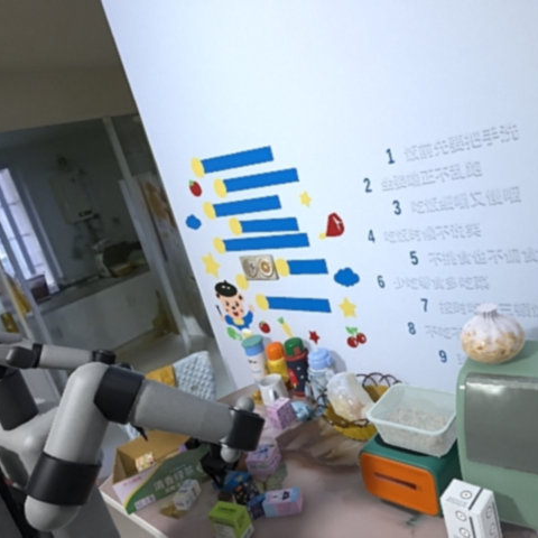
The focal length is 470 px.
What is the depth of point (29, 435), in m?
0.79
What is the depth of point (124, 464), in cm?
142.8
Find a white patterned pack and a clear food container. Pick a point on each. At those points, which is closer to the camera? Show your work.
White patterned pack: at (479, 512), depth ≈ 82.7 cm
Clear food container: at (411, 416), depth ≈ 99.5 cm
Compare the depths: 82.7 < 99.5
Closer to the camera: white patterned pack
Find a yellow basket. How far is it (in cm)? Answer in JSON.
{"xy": [365, 428], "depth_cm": 125.7}
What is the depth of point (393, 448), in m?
1.02
